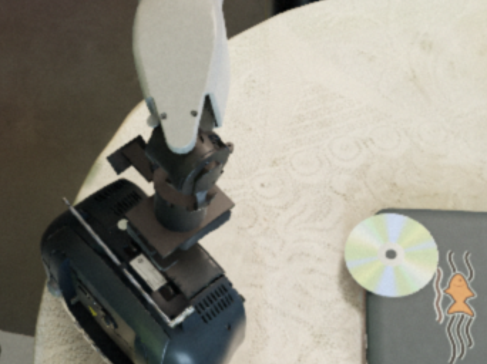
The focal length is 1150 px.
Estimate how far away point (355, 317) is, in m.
1.508
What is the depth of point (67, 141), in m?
2.642
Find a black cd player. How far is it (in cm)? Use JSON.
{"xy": [84, 263], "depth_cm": 135.2}
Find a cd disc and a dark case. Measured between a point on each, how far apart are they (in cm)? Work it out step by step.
Cd disc: at (409, 273), depth ~ 149.3 cm
Dark case: at (417, 339), depth ~ 145.0 cm
Offset across the image ~ 7.8 cm
Depth offset = 149.3 - 145.0 = 4.3 cm
Total distance = sqrt(offset across the image**2 + depth offset**2) = sqrt(7.8**2 + 4.3**2) = 8.9 cm
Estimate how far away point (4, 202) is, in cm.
257.3
